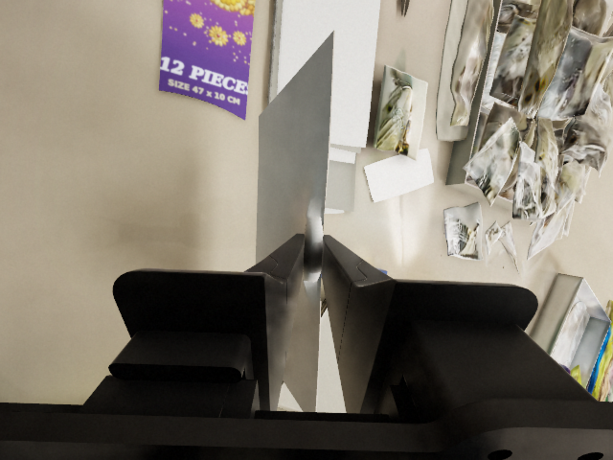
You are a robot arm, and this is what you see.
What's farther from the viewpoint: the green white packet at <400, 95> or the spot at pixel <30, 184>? From the camera's viewpoint, the farther of the green white packet at <400, 95> and the spot at pixel <30, 184> is the green white packet at <400, 95>.
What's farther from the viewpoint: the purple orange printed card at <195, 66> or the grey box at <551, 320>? From the camera's viewpoint, the farther of the purple orange printed card at <195, 66> and the grey box at <551, 320> is the grey box.
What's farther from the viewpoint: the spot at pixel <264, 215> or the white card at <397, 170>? From the camera's viewpoint, the farther of the spot at pixel <264, 215> and the white card at <397, 170> is the white card at <397, 170>.
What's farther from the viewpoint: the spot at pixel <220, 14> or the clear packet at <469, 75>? From the camera's viewpoint, the farther of the spot at pixel <220, 14> and the clear packet at <469, 75> is the clear packet at <469, 75>.
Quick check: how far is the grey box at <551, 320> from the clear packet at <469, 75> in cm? Measured in 3D, the distance from the grey box at <551, 320> to the clear packet at <469, 75> is 61.8cm.
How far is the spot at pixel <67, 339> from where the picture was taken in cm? In camera coordinates, the spot at pixel <67, 339> has a depth of 22.2cm.
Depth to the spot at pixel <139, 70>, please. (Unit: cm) The range from the camera to the spot at pixel <139, 70> is 22.4cm.
